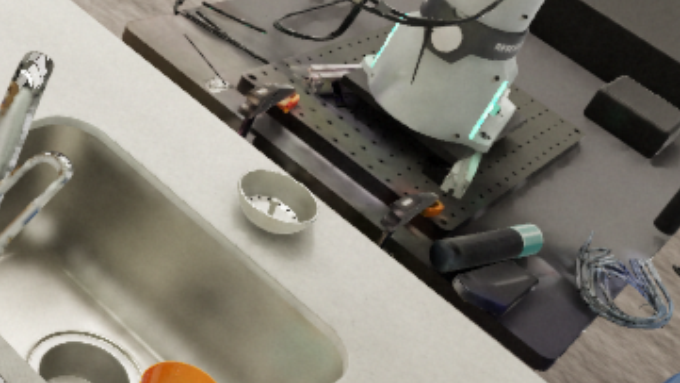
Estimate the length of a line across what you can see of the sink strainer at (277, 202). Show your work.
Real span ≈ 8.1 cm
Opposite edges: (237, 183), (314, 221)
Span in the image = √((314 − 237)² + (221 − 183)²) = 86 px
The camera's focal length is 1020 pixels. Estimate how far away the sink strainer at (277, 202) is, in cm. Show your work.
Depth = focal length × real span / span in the image = 1020 × 8.1 / 86 = 96.1 cm
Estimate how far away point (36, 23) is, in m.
1.115
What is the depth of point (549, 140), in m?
1.356
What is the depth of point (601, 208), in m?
1.305
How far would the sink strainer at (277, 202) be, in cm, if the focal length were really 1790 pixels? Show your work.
Depth = focal length × real span / span in the image = 1790 × 8.1 / 86 = 168.6 cm
